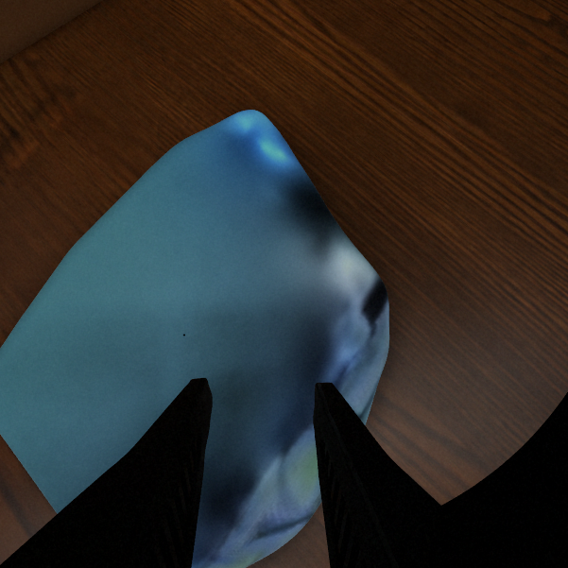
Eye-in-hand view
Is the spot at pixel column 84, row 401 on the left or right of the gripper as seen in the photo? Left
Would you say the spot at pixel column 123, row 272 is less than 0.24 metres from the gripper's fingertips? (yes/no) Yes
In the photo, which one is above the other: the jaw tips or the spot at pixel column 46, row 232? The spot at pixel column 46, row 232
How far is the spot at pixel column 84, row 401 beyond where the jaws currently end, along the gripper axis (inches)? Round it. 2 inches
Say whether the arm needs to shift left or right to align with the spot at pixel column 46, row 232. Left
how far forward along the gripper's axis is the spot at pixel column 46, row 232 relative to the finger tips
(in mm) 138 millimetres
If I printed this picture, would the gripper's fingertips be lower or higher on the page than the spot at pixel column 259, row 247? Lower
